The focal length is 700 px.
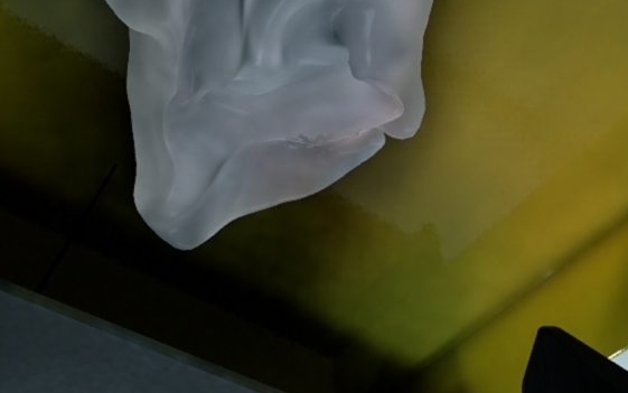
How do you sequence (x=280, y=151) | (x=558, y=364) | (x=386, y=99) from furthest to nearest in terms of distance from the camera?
1. (x=280, y=151)
2. (x=386, y=99)
3. (x=558, y=364)

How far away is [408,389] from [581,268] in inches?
3.24

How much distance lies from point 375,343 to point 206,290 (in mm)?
65

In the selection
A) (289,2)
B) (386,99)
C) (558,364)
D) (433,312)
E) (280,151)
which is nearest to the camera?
(558,364)

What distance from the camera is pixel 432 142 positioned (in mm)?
199

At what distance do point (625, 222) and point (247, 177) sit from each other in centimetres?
11.9

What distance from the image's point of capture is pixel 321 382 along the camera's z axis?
0.884 ft

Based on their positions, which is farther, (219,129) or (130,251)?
(130,251)

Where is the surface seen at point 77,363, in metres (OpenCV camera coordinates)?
(-0.059, 0.042, 0.175)

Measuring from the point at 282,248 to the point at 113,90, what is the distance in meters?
0.073

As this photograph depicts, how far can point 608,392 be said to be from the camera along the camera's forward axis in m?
0.090

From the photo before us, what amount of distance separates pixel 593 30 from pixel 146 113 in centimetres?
11.3

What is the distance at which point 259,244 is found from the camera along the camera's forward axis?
0.223m

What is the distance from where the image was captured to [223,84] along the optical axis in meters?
0.159

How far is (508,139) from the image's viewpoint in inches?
7.83

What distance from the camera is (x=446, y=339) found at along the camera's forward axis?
255 millimetres

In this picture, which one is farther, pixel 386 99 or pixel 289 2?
pixel 386 99

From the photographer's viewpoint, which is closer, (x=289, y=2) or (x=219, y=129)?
(x=289, y=2)

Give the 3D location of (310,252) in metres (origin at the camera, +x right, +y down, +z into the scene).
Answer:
(-0.001, 0.018, 0.225)

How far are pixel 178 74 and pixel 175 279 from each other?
90mm

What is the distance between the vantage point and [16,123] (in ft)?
0.628

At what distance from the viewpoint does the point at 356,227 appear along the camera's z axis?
0.219 meters

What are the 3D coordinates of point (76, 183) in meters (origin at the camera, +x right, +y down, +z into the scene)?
(-0.070, -0.004, 0.205)
